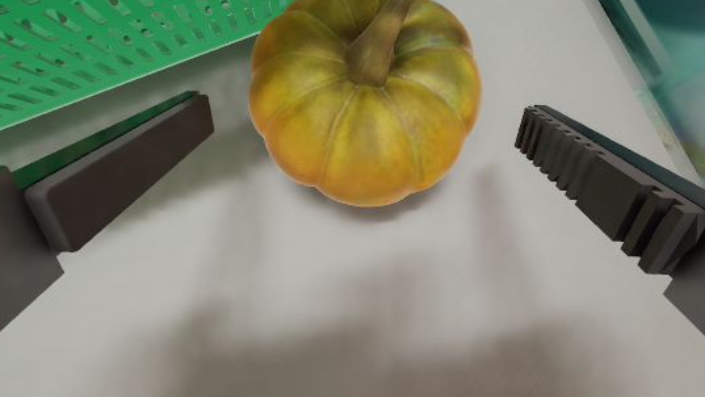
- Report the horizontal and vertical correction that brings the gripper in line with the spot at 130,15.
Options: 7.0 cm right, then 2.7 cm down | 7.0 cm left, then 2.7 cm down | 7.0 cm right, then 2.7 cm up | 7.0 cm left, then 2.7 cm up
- 7.0 cm left, then 2.7 cm up
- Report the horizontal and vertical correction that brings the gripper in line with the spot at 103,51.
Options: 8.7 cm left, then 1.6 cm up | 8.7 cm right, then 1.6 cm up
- 8.7 cm left, then 1.6 cm up
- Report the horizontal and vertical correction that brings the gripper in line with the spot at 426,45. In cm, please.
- 1.8 cm right, then 2.0 cm up
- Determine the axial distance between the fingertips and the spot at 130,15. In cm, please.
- 1.3 cm
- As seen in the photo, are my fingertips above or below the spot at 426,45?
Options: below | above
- below
